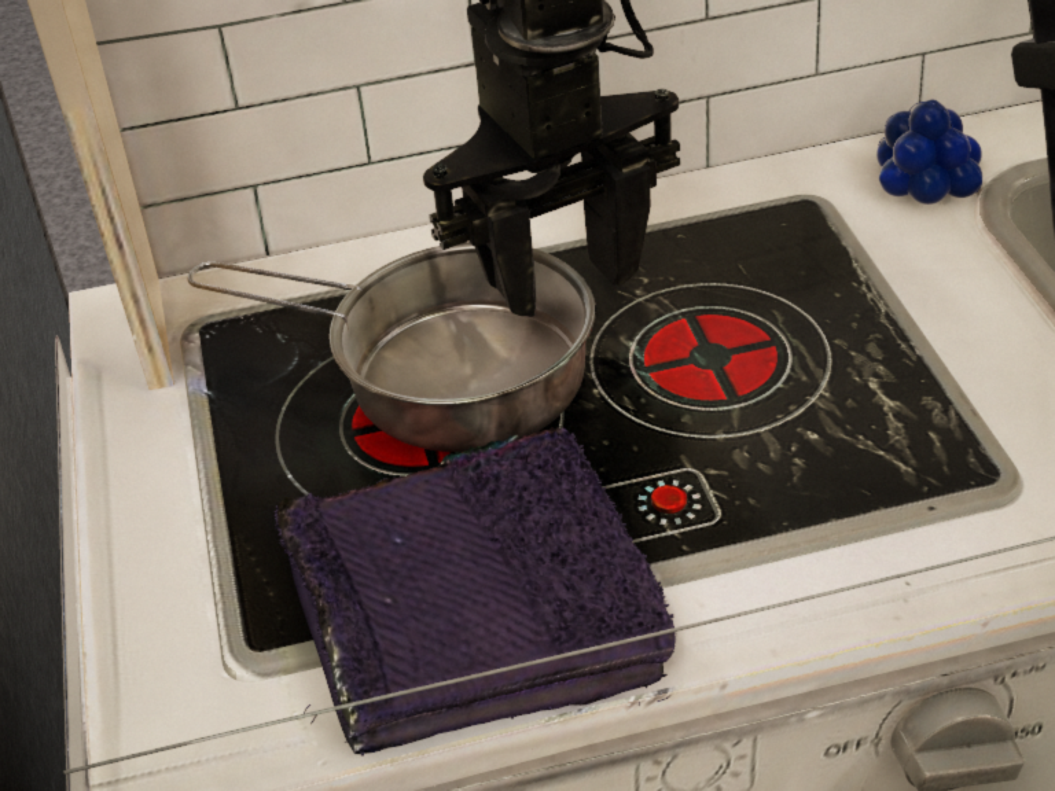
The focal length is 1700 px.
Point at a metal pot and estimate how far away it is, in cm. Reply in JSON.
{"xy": [392, 349], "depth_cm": 66.9}
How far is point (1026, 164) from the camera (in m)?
0.733
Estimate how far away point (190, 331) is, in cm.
68.9
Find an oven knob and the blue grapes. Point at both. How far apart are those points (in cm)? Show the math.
Oven knob: at (973, 746), depth ≈ 58.6 cm
Blue grapes: at (934, 153), depth ≈ 71.6 cm
Difference across the image ≈ 22.3 cm
Depth difference = 71.6 − 58.6 = 13.0 cm
Total distance = √(difference across the image² + depth difference²) = √(22.3² + 13.0²) = 25.8 cm
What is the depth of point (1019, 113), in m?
0.773
